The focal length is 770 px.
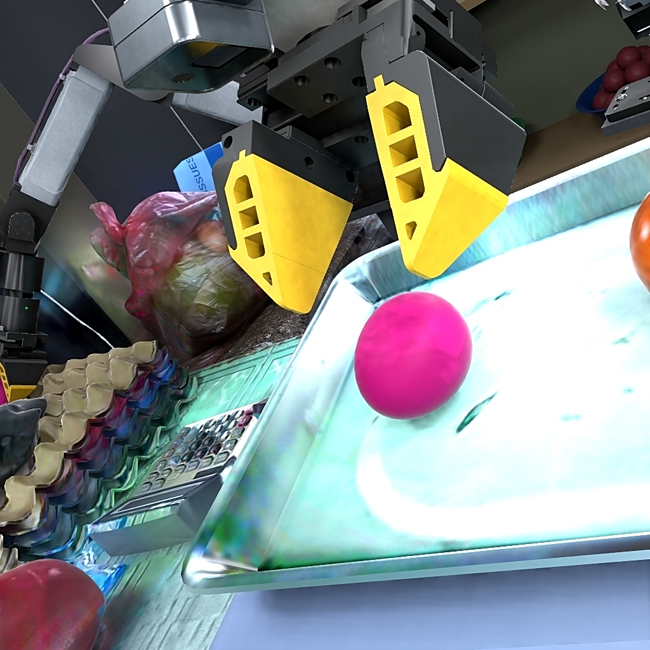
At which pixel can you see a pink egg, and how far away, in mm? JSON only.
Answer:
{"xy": [424, 369], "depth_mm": 278}

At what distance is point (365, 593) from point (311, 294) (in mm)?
117

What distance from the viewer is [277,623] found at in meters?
0.277

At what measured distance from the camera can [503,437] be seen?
26.5cm

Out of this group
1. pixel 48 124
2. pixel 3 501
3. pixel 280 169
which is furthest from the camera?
pixel 48 124

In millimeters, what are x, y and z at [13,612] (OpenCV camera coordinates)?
(-242, 223, 601)

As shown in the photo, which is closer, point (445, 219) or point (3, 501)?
point (445, 219)

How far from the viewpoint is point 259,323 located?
1.209m

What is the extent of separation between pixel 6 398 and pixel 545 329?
2.974ft

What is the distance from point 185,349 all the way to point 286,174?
93.9 centimetres

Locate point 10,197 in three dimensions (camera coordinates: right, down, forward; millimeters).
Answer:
(-405, -165, 994)

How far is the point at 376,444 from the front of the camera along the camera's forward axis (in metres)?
0.308

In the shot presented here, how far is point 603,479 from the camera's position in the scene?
224 mm

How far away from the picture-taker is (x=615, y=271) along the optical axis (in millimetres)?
305

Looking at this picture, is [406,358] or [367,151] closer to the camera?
[406,358]

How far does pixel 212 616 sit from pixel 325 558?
376 millimetres

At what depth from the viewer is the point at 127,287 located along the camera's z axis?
139.6 cm

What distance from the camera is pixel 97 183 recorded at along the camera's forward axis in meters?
1.572
